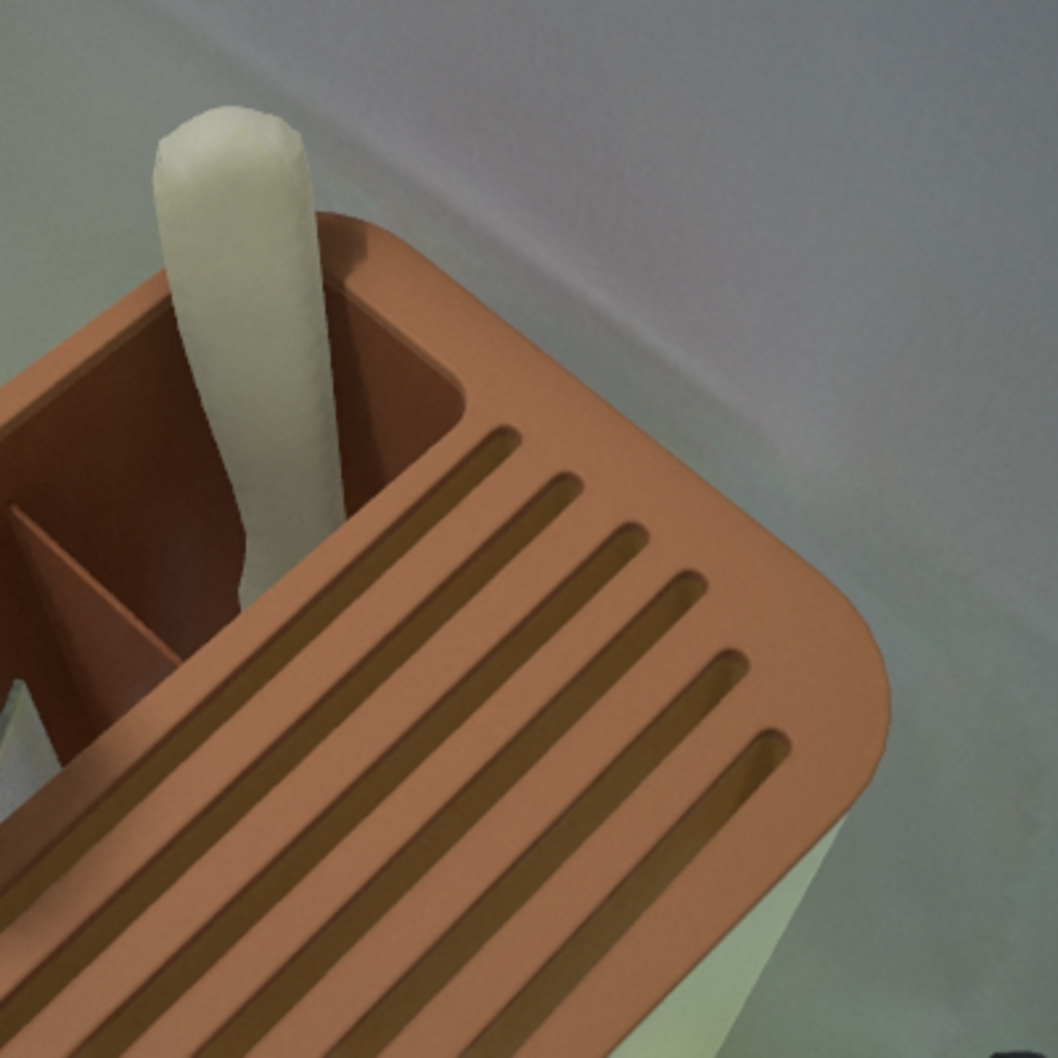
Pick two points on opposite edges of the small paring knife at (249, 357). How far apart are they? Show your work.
Real size ~ 2.2 cm
Endpoints: (191, 366), (327, 345)
Apparent size = sqrt((327 - 191)**2 + (366 - 345)**2) = 138 px
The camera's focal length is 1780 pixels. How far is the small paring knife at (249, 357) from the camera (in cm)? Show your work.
Distance from the camera = focal length * real size / apparent size = 1780 * 2.2 / 138 = 28.4 cm
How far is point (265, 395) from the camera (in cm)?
29.3
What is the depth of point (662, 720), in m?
0.250
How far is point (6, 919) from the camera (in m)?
0.245
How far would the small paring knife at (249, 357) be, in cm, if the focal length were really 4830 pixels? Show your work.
Distance from the camera = focal length * real size / apparent size = 4830 * 2.2 / 138 = 77.0 cm
